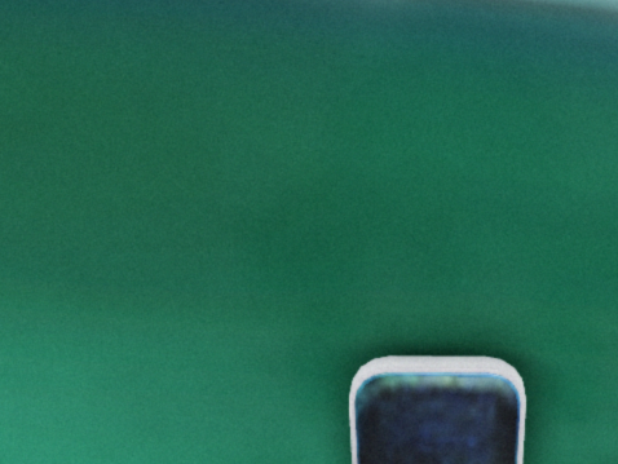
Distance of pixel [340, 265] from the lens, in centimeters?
15.4 cm from the camera.
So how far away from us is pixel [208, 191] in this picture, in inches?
Maybe 6.1 in.
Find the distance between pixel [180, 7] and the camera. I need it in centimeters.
Its depth is about 14.6 cm.
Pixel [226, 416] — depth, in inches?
Roughly 6.6 in.
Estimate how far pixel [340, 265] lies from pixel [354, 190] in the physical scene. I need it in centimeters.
Approximately 1.6 cm.
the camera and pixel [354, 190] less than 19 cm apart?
Yes
